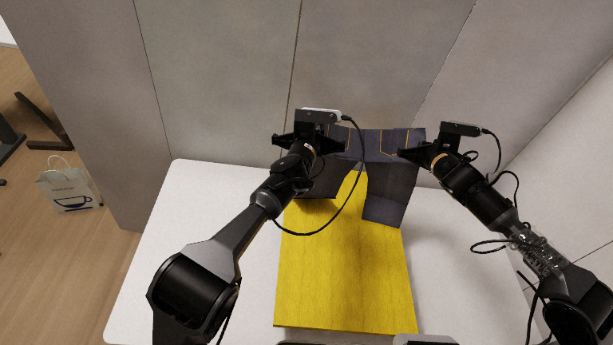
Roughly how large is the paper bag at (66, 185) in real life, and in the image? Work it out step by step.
True size ~ 32.6 cm
Edges: (47, 161), (86, 209)
Size in the image = sqrt((86 - 47)**2 + (209 - 161)**2) = 62 px
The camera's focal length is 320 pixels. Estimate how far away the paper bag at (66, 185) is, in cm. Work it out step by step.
Distance from the camera = focal length * true size / size in the image = 320 * 32.6 / 62 = 168.3 cm
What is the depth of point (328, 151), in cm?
69.9
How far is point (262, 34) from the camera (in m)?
0.797
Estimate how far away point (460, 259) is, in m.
1.048
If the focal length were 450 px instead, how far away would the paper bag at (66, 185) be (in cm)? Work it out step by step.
Distance from the camera = focal length * true size / size in the image = 450 * 32.6 / 62 = 236.6 cm
